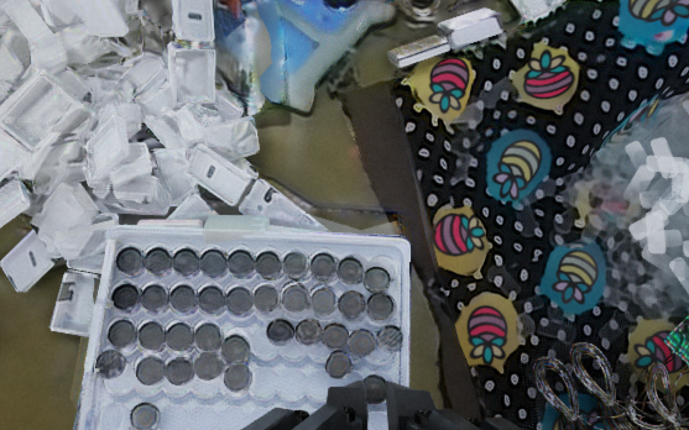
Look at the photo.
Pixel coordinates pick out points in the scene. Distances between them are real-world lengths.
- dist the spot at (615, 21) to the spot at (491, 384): 17.4 centimeters
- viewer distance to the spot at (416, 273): 26.3 centimeters
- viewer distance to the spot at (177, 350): 23.1 centimeters
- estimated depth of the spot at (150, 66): 26.5 centimeters
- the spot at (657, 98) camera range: 25.9 centimeters
